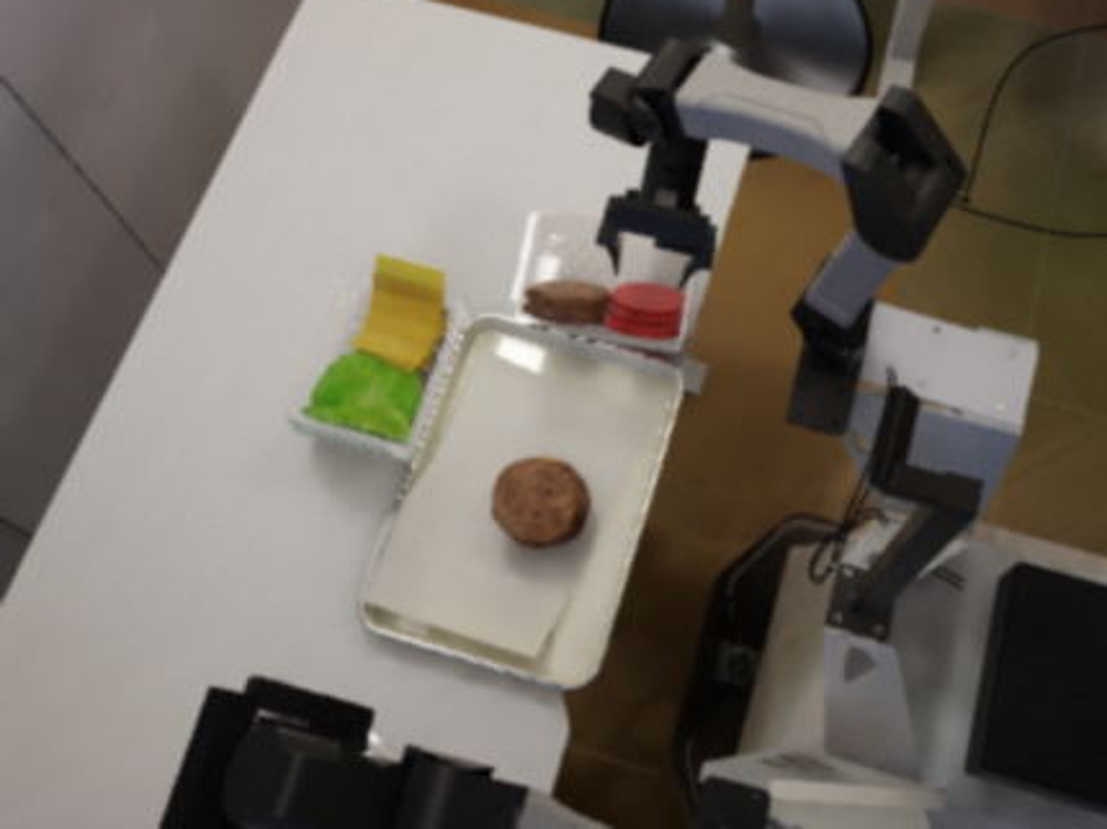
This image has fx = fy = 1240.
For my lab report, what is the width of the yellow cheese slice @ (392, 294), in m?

0.08 meters

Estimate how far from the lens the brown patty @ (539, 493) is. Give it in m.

1.27 meters

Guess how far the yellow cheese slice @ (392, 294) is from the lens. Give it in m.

1.37 meters

